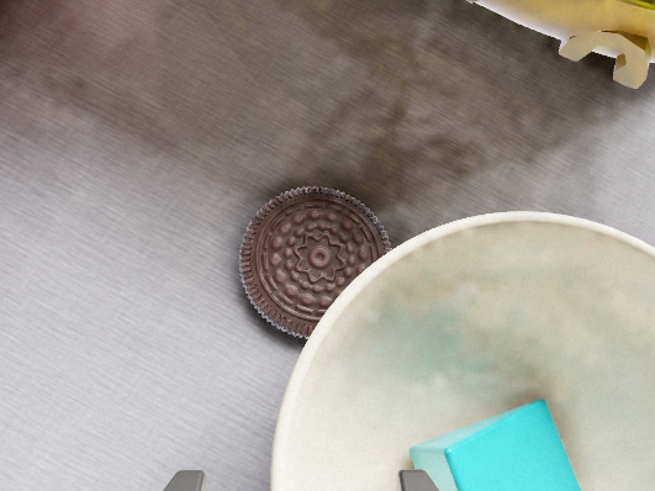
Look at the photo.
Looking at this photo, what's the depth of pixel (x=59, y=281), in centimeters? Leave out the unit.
22.6
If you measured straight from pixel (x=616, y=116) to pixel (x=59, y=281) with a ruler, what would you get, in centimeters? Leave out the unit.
18.0
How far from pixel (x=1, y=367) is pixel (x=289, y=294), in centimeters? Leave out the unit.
7.9
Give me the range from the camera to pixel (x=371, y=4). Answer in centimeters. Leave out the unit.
26.4
